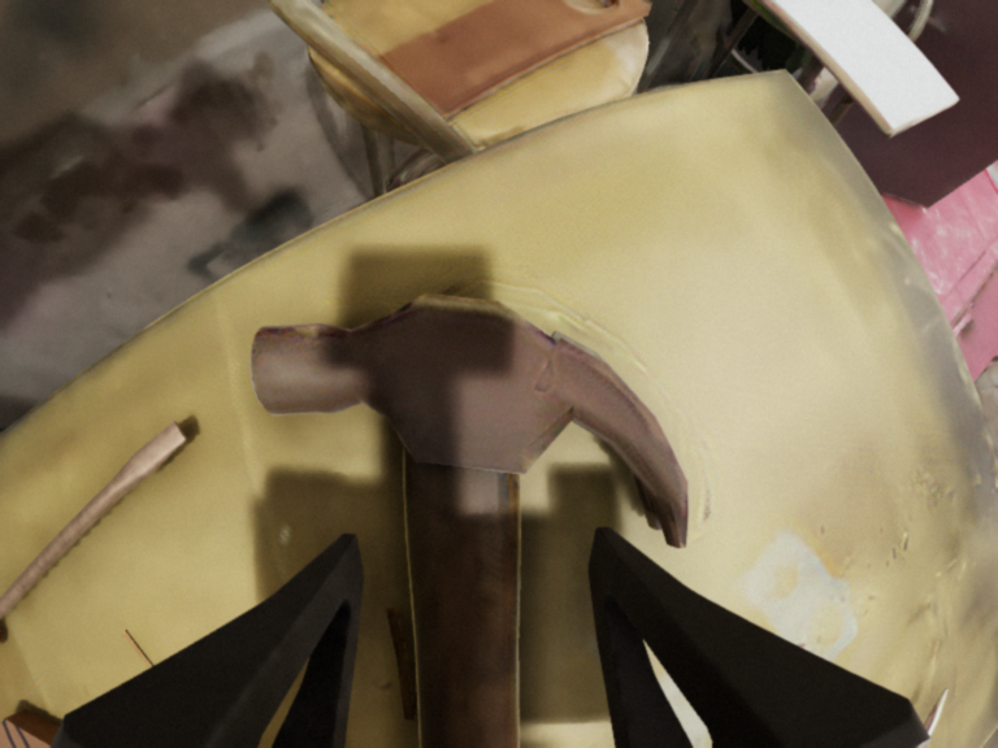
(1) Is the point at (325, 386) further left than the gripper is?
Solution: yes
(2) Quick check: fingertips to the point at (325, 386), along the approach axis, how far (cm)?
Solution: Around 2.6 centimeters to go.
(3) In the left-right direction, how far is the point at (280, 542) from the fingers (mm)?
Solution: For the point at (280, 542): 58 millimeters left.
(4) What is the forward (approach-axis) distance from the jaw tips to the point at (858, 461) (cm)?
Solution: Around 2.9 centimeters to go.
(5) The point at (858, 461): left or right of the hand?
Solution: Right for the point at (858, 461).
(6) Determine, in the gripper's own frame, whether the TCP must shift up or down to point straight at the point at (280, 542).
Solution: The gripper should go down.
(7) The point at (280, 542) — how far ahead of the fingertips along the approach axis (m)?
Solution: 0.021 meters in the pointing direction.
